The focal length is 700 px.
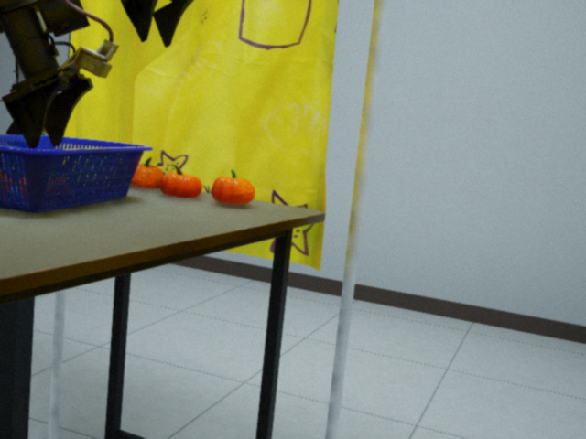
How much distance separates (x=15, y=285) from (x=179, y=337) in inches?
86.23

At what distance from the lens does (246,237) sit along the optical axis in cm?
110.6

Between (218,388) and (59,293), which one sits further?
(218,388)

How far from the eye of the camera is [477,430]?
7.307ft

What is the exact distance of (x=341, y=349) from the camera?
4.792 ft

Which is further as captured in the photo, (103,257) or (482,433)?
(482,433)

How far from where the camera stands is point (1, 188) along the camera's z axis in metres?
1.050

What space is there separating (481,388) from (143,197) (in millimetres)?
1726

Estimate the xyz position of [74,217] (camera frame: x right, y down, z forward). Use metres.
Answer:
(-0.326, -0.003, 1.051)

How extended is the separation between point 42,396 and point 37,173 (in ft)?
4.401

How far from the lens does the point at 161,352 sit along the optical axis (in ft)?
8.647

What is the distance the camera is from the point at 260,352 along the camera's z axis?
9.006 ft

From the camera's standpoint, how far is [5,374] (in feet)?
5.064

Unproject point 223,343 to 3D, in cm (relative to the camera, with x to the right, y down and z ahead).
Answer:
(-27.6, 49.4, 280.9)

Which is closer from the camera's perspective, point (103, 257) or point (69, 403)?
point (103, 257)

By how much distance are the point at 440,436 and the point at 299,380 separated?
559 millimetres

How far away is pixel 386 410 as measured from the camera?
2313 millimetres
